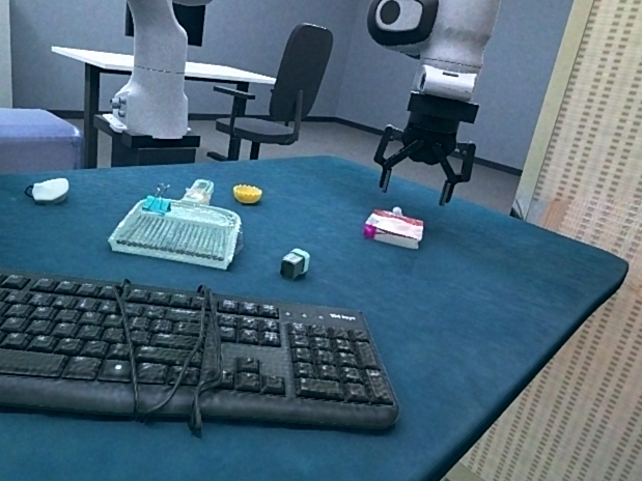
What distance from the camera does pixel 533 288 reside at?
0.690 metres

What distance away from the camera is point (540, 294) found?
2.213ft

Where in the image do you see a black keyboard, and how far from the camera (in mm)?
(40, 335), 349 mm

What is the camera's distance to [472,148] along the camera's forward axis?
73.1 centimetres

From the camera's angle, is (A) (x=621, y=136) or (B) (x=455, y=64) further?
(A) (x=621, y=136)

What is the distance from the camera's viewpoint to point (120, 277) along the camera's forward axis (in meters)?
0.486

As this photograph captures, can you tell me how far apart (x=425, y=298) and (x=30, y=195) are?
21.49 inches

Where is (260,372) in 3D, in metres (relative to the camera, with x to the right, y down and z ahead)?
(-0.048, 0.102, 0.370)

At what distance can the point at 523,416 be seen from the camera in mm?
1140

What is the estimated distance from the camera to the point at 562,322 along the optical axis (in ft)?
2.000

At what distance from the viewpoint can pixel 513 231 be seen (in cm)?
93.5

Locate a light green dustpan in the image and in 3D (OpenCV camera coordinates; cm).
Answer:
(180, 238), at (-17.0, -0.2, 56.2)

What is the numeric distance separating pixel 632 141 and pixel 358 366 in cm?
79.7

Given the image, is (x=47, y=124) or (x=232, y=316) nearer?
(x=232, y=316)

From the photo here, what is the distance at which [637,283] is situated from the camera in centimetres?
95.7

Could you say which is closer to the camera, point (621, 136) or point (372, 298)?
point (372, 298)

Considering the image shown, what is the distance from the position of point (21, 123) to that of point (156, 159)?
0.266 metres

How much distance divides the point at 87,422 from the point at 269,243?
14.56 inches

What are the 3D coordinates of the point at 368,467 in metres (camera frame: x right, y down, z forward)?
(0.031, 0.153, 0.332)
